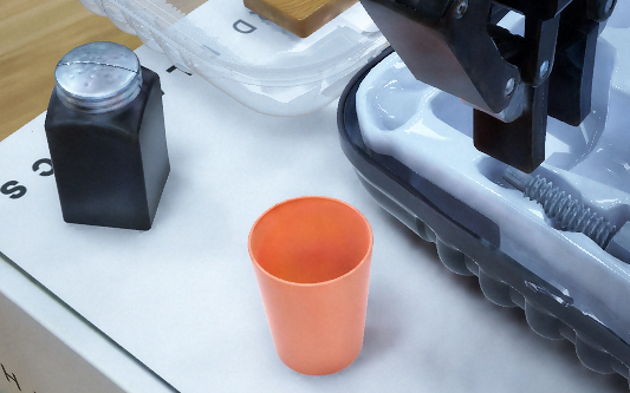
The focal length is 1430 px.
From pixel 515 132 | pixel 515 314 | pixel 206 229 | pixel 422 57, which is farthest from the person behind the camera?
pixel 206 229

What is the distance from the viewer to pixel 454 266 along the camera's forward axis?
1.624ft

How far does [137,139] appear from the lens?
0.505m

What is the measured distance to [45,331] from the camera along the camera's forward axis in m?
0.515

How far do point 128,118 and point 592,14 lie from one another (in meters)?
0.173

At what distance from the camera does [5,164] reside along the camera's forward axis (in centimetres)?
57.0

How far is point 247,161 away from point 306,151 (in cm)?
2.4

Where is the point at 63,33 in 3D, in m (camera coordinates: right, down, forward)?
(-0.142, -0.092, 0.807)

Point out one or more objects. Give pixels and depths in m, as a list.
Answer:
- black salt shaker (116, 125): 0.502 m
- orange cup (325, 276): 0.497 m

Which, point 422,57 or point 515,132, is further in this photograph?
point 515,132

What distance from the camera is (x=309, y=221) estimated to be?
481mm

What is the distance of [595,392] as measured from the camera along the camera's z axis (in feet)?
1.566

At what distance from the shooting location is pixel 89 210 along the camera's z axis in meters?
0.536

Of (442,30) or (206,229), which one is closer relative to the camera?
(442,30)

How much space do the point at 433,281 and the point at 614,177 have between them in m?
0.074

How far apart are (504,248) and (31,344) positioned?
185 millimetres

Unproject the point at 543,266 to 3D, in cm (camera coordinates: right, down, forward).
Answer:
(7.3, 2.2, 46.0)

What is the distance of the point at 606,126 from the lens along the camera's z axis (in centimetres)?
51.3
